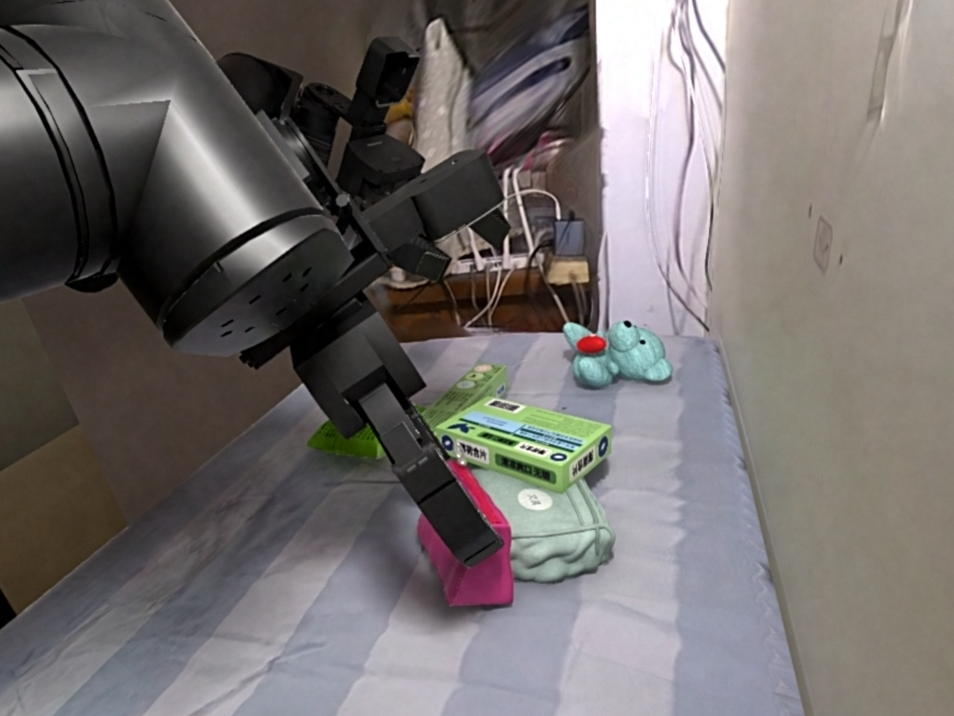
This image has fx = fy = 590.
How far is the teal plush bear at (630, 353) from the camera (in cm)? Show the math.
Physical size ~ 9.0 cm
Edges: (577, 355), (664, 352)
Apparent size = sqrt((664 - 577)**2 + (355 - 352)**2) = 87 px
Depth = focal length * physical size / apparent size = 590 * 9.0 / 87 = 61.0 cm
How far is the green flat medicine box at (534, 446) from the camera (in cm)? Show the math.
Physical size ~ 13.3 cm
Edges: (440, 424), (599, 462)
Apparent size = sqrt((599 - 440)**2 + (462 - 424)**2) = 163 px
Depth = focal length * physical size / apparent size = 590 * 13.3 / 163 = 48.1 cm
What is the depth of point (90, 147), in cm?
16.9
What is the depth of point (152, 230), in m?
0.187
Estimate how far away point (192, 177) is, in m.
0.185
